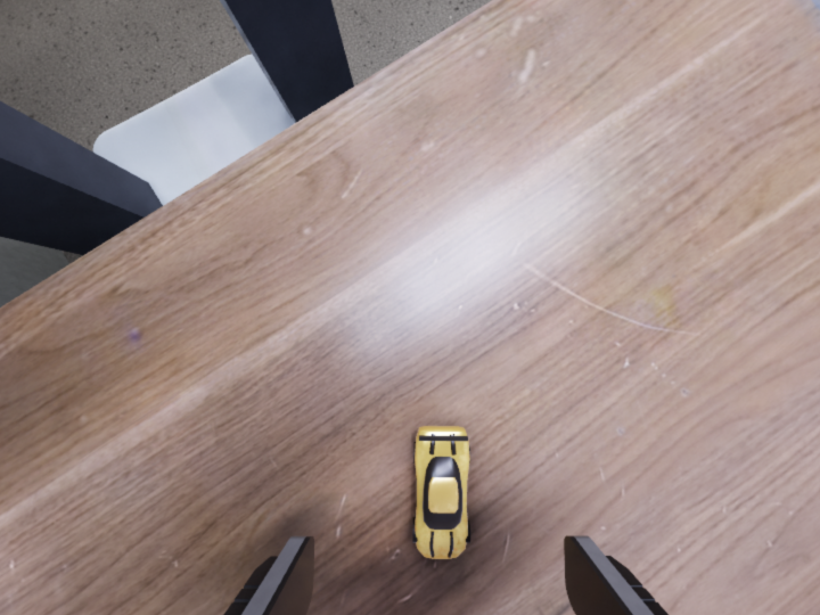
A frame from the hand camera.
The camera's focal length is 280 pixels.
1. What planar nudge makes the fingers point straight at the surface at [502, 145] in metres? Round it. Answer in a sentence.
Lining the jaws up with the surface at [502, 145] requires a translation of 0.05 m right and 0.20 m up.
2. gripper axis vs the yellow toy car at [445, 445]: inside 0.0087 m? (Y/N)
N
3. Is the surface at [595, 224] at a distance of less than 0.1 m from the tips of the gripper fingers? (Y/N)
N
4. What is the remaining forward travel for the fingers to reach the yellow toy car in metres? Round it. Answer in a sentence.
Moving straight along its axis, the tool tip reaches the level of the yellow toy car after 0.05 m.
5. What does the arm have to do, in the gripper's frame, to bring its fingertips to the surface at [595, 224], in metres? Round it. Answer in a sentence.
In the gripper frame, the offset from the fingertips to the surface at [595, 224] is 0.10 m right, 0.14 m up and 0.06 m forward.
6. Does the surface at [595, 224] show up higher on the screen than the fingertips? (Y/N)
Y.
